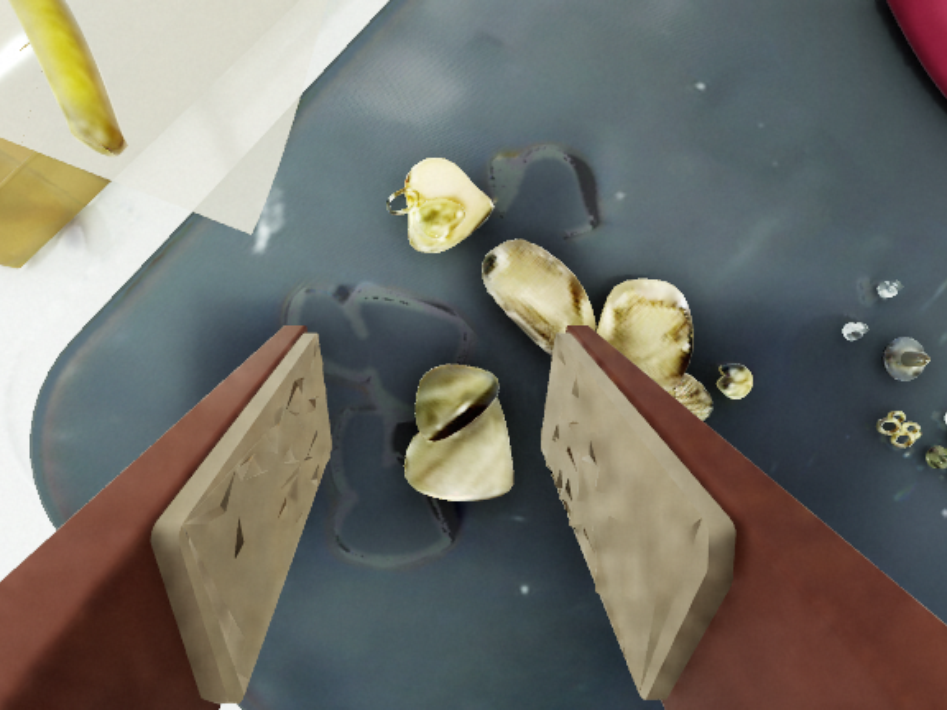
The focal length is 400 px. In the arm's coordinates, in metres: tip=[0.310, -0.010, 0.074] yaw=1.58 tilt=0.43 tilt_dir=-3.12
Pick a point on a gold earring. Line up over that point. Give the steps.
Gold earring: at (472, 459)
Going straight down, the gripper lands at: (436, 384)
Error right in the picture ≈ 0.008 m
Error up in the picture ≈ -0.017 m
Picture right, in the arm's axes = (cos(yaw), sin(yaw)) = (cos(1.58), sin(1.58)) = (-0.009, 1.000)
Picture up, in the arm's axes = (-sin(yaw), cos(yaw)) = (-1.000, -0.009)
Move = error right × picture right + error up × picture up = 0.008 × (-0.009, 1.000) + (-0.017) × (-1.000, -0.009) = (0.017, 0.008) m
New position = tip + move = (0.310, -0.010) + (0.017, 0.008) = (0.327, -0.002) m
Length of the move = √(0.017² + 0.008²) = 0.019 m
Lined up before moving (within 0.02 m)? 0.019 < 0.02, so yes
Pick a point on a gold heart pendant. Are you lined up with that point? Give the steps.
Gold heart pendant: at (448, 207)
Going straight down, the gripper lands at: (436, 384)
Error right in the picture ≈ 0.002 m
Error up in the picture ≈ 0.039 m
Picture right, in the arm's axes = (cos(yaw), sin(yaw)) = (cos(1.58), sin(1.58)) = (-0.009, 1.000)
Picture up, in the arm's axes = (-sin(yaw), cos(yaw)) = (-1.000, -0.009)
Move = error right × picture right + error up × picture up = 0.002 × (-0.009, 1.000) + 0.039 × (-1.000, -0.009) = (-0.039, 0.002) m
New position = tip + move = (0.310, -0.010) + (-0.039, 0.002) = (0.271, -0.008) m
Length of the move = √((-0.039)² + 0.002²) = 0.039 m
Lined up (within 0.02 m)? 0.039 ≥ 0.02, so no
